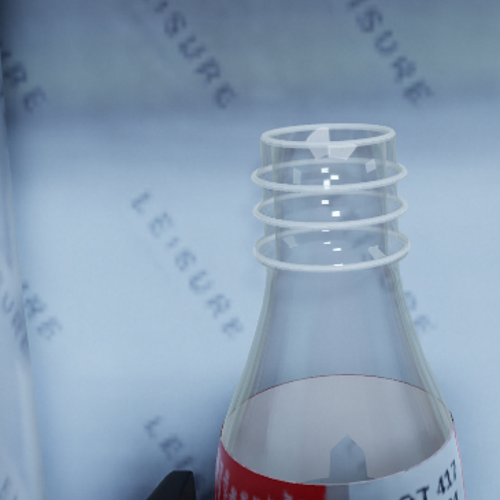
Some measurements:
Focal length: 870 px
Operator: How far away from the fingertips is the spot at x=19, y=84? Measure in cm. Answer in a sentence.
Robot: Measured at the fingertips, my distance to the spot at x=19, y=84 is 7.6 cm.
